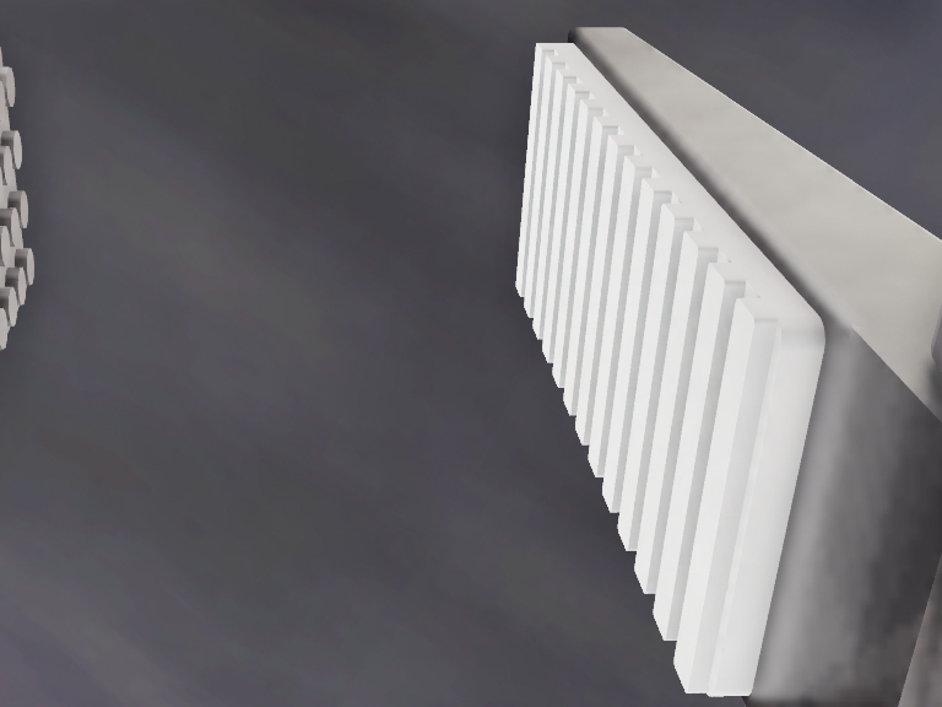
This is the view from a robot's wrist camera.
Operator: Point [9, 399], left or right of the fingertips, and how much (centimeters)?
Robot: Best guess: 3.3cm to the left.
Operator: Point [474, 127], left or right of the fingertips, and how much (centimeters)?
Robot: Best guess: 2.3cm to the right.
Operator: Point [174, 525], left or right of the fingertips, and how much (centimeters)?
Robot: Best guess: 1.4cm to the left.
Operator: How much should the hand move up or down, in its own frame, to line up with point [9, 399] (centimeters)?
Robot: 3.7cm down.
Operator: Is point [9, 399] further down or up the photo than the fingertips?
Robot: Point [9, 399] is further down in the photo.
